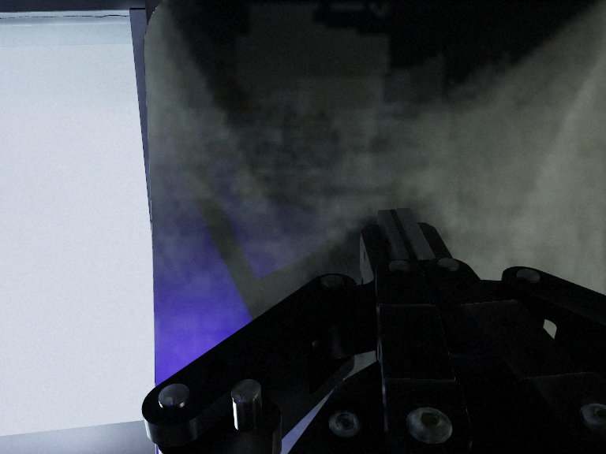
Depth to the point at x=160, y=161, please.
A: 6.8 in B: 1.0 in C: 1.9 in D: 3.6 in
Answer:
A: 6.8 in
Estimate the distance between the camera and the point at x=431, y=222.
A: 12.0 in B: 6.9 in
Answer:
B: 6.9 in
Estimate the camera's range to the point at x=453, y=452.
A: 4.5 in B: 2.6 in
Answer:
B: 2.6 in
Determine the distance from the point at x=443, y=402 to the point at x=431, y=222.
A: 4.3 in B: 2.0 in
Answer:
A: 4.3 in
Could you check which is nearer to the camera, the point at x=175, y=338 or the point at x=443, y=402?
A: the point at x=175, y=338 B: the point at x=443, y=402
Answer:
B: the point at x=443, y=402
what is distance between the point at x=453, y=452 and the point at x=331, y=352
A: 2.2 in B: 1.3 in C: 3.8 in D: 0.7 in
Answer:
A: 2.2 in
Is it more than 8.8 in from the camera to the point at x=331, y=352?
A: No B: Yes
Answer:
A: No
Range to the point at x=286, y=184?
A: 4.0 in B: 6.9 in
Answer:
B: 6.9 in
